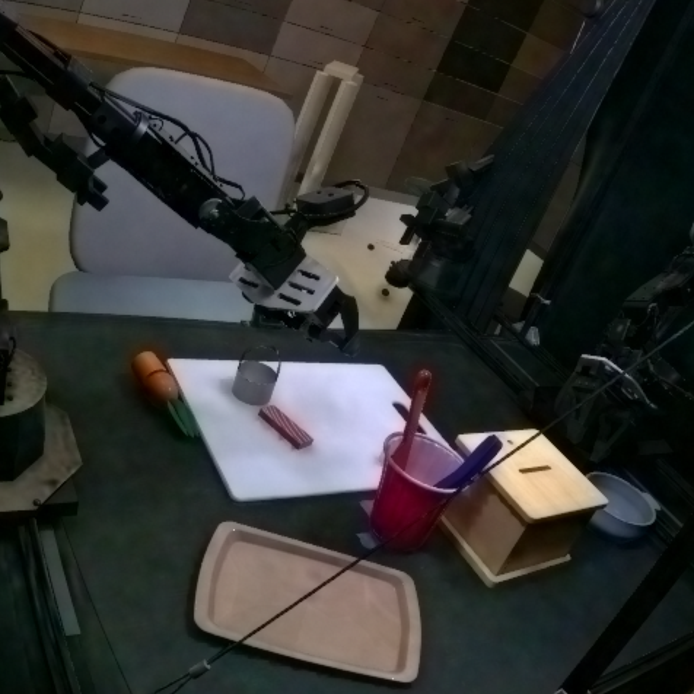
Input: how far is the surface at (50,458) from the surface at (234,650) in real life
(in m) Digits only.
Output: 0.263
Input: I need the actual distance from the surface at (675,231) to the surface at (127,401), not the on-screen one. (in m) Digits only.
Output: 0.978
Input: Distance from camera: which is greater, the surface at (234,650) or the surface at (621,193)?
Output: surface at (621,193)
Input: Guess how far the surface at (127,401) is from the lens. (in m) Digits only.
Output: 0.878
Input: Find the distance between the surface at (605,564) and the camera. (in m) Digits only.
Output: 0.901
